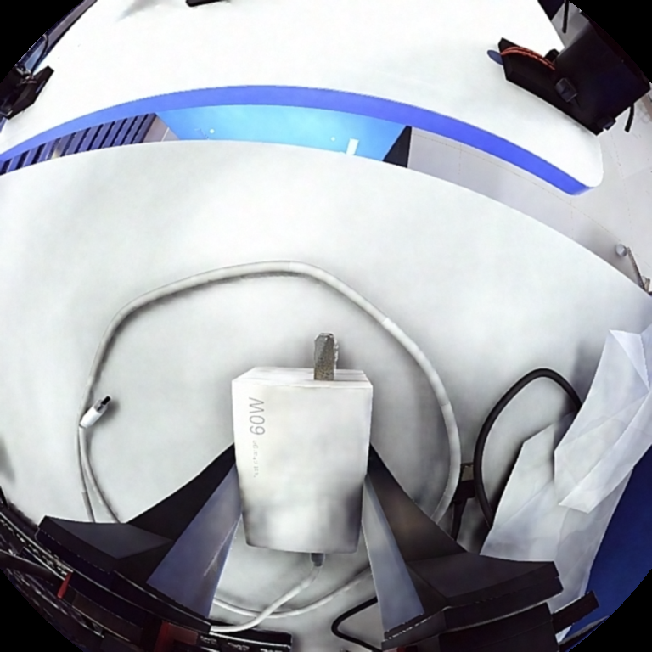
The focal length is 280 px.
Relative to where the gripper currently aims, the white charging cable seen at (441, 392) lies 2.1 inches to the right and 0.8 inches up.
In the gripper's forward direction, the gap from the tips to the white charging cable seen at (441, 392) measures 0.3 inches.
